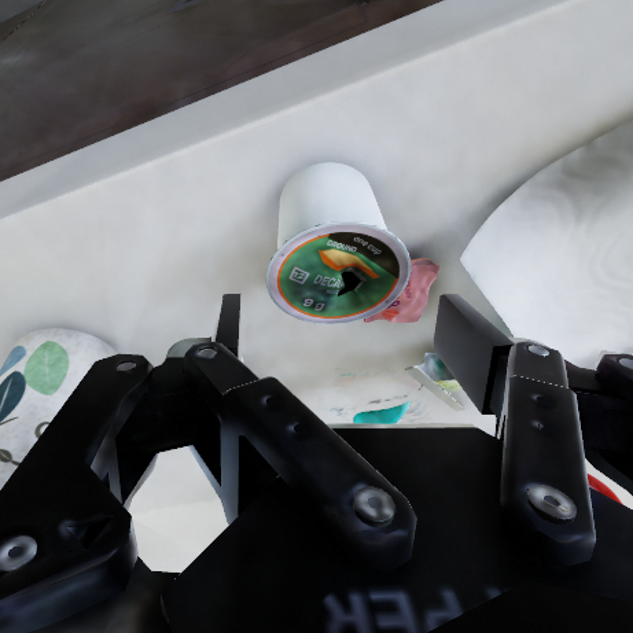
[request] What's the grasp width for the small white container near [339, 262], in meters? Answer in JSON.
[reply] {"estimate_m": 0.047}
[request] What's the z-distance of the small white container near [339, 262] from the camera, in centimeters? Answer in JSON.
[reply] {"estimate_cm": 15.9}
